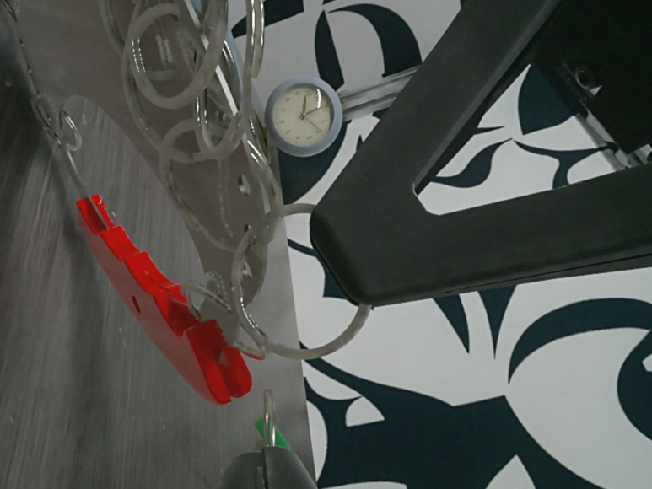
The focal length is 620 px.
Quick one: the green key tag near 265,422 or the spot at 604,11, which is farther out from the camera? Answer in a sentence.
The spot at 604,11 is further away.
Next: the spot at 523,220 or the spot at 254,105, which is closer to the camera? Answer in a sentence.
It looks like the spot at 523,220 is nearer.
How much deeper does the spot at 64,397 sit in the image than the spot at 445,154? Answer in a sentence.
The spot at 64,397 is farther by 9.1 centimeters.
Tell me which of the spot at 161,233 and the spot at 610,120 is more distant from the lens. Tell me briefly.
The spot at 161,233.
